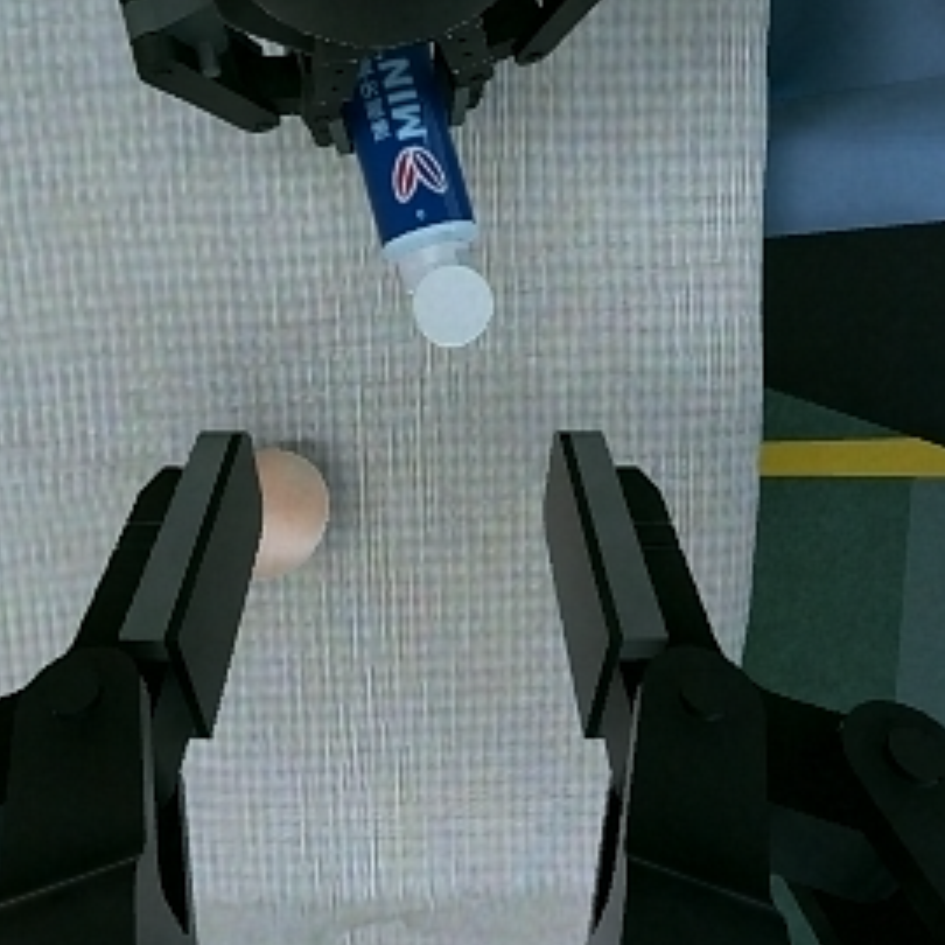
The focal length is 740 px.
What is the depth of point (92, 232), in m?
0.385
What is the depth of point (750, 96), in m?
0.382
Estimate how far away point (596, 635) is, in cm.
8.7
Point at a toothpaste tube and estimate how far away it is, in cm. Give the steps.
Location: (411, 113)
Edges: (371, 212), (464, 187)
Apparent size = √((464 − 371)² + (212 − 187)²) = 96 px
Physical size ≈ 3.3 cm
Depth = focal length × physical size / apparent size = 740 × 3.3 / 96 = 25.4 cm
